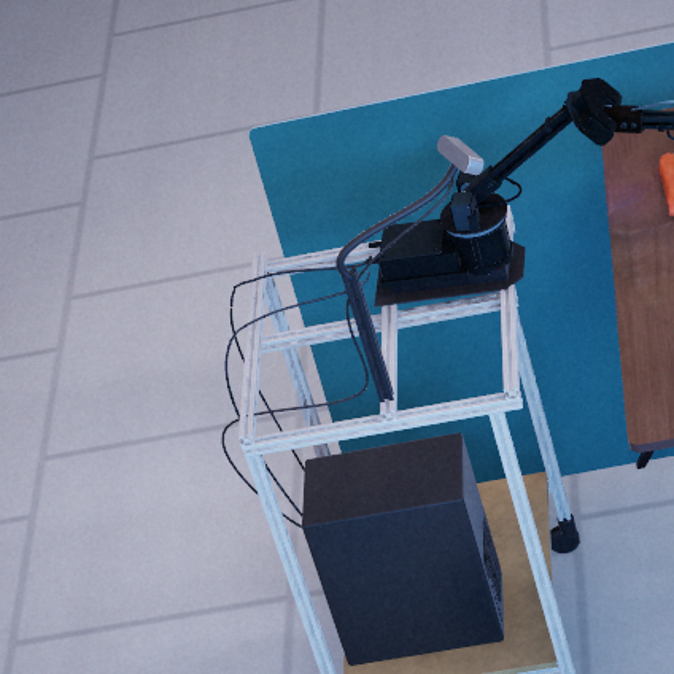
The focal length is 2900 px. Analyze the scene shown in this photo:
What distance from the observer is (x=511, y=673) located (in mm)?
4457

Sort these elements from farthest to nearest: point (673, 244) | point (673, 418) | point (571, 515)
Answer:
point (571, 515)
point (673, 244)
point (673, 418)

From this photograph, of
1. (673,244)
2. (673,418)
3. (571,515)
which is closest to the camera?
(673,418)

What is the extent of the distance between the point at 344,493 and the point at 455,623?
0.278 metres

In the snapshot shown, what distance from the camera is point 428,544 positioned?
4.380m

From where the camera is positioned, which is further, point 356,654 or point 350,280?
point 356,654

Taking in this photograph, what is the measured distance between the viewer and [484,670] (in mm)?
4464

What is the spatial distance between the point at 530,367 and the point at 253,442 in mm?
631

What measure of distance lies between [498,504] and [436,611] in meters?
0.349

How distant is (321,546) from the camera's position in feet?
14.392

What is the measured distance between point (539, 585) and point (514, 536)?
0.348 metres

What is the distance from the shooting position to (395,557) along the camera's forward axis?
4397 millimetres

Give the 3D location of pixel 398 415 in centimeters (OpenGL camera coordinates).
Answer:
(8.8, -11.3, -416.9)

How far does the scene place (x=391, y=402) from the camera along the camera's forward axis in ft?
13.635

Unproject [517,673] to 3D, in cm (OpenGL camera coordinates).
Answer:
(27.7, -51.6, -445.6)

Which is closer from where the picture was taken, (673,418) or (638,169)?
(673,418)

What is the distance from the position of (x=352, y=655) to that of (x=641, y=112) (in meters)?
0.998

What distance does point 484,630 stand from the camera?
4.485 meters

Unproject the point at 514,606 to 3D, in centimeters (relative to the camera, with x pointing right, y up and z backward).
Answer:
(27.8, -42.3, -455.9)

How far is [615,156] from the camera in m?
4.486

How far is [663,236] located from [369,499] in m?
0.592

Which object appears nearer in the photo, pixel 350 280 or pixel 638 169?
pixel 350 280

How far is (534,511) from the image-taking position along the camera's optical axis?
4725 millimetres
